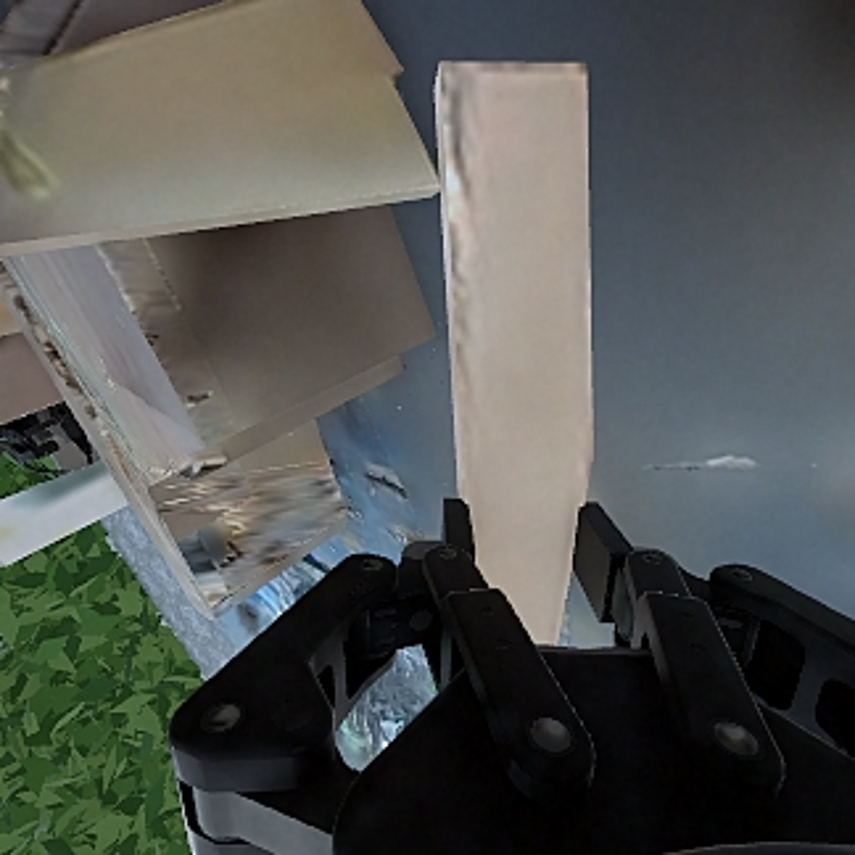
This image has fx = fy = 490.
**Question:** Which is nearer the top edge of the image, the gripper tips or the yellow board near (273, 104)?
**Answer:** The yellow board near (273, 104) is nearer the top of the image than the gripper tips.

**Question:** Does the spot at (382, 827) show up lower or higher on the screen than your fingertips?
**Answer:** In the frame, the spot at (382, 827) appears lower than the fingertips.

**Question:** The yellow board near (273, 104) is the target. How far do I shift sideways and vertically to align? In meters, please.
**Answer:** Correction is 0.101 m left and 0.156 m up.

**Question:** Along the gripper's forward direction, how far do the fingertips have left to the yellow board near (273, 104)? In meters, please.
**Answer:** Roughly 0.098 m.

